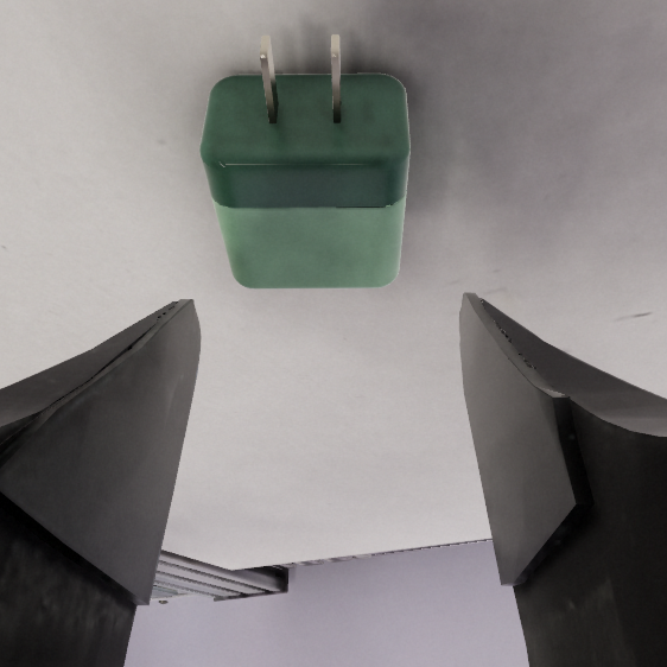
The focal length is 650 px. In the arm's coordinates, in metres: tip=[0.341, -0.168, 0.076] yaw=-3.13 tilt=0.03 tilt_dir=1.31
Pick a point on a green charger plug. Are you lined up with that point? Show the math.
Green charger plug: at (338, 220)
Spot straight below the gripper: (326, 255)
Offset right in the picture ~ 0.003 m
Offset up in the picture ~ 0.012 m
Picture right, in the arm's axes = (cos(yaw), sin(yaw)) = (cos(-3.13), sin(-3.13)) = (-1.000, -0.012)
Picture up, in the arm's axes = (-sin(yaw), cos(yaw)) = (0.012, -1.000)
Move = offset right * picture right + offset up * picture up = 0.003 * (-1.000, -0.012) + 0.012 * (0.012, -1.000) = (-0.003, -0.012) m
Goal = tip + move = (0.341, -0.168) + (-0.003, -0.012) = (0.338, -0.180) m
Distance to move = sqrt((-0.003)**2 + (-0.012)**2) = 0.012 m
Lined up (within 0.02 m)? 0.012 < 0.02, so yes
